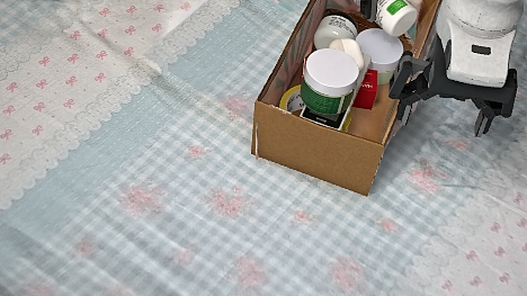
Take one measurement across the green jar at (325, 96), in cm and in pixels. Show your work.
True span ≈ 6.5 cm
Edges: (299, 91), (350, 102)
Apparent span = sqrt((350 - 299)^2 + (102 - 91)^2) = 52 px
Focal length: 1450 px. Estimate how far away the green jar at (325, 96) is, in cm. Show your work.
Distance from the camera = focal length * true span / apparent span = 1450 * 6.5 / 52 = 181.2 cm
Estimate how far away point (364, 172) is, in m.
1.811
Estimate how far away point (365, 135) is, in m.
1.898
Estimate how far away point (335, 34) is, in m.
1.943
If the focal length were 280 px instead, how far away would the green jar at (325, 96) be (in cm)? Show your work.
Distance from the camera = focal length * true span / apparent span = 280 * 6.5 / 52 = 35.0 cm
